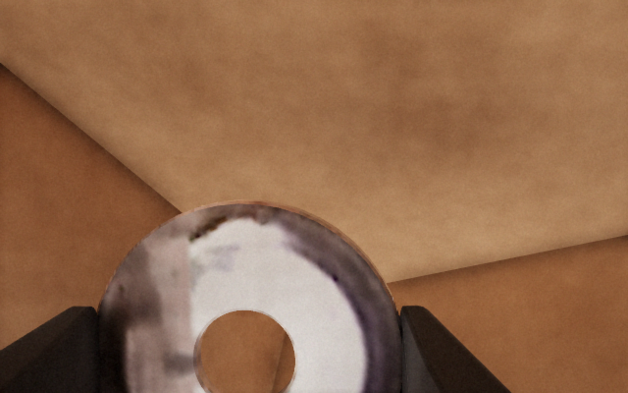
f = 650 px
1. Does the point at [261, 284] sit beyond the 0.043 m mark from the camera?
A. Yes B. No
A.
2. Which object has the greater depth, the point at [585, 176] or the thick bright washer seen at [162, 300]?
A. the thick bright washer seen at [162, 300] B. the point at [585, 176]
B.
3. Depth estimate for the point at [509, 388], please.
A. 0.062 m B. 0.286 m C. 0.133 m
C.
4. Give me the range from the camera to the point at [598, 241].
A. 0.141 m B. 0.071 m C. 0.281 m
A.
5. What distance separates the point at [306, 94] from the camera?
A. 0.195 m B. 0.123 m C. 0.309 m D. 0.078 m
B.
